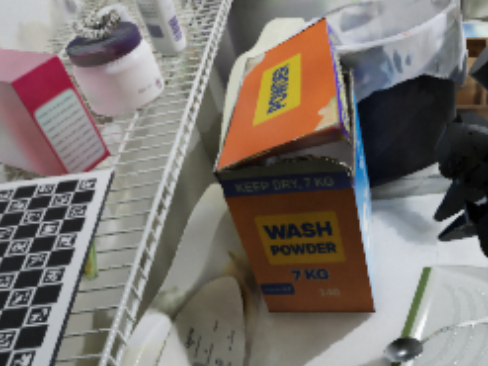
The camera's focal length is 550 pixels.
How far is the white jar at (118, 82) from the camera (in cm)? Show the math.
Real size ≈ 10.0 cm
Opposite edges: (85, 95), (157, 68)
Size in pixels = √((157 − 85)² + (95 − 68)²) = 77 px
Depth = focal length × real size / size in pixels = 550 × 10.0 / 77 = 71.4 cm
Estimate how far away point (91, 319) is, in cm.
103.4
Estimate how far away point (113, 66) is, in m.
0.68
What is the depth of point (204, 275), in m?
0.75
